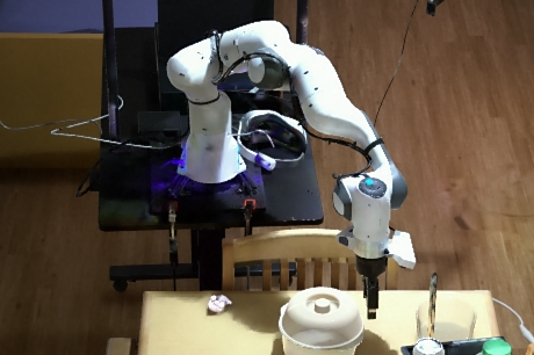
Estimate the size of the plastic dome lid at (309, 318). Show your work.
Actual size ≈ 19.7 cm
Opposite edges: (280, 318), (361, 318)
Size in pixels = 361 - 280 = 81 px
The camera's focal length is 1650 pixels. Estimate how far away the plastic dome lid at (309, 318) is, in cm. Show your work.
Depth = focal length × actual size / size in pixels = 1650 × 19.7 / 81 = 401.3 cm
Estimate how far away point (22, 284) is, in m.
5.642
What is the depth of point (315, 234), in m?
4.357
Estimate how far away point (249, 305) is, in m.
4.254
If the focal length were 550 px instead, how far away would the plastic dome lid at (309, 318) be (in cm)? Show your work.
Depth = focal length × actual size / size in pixels = 550 × 19.7 / 81 = 133.8 cm
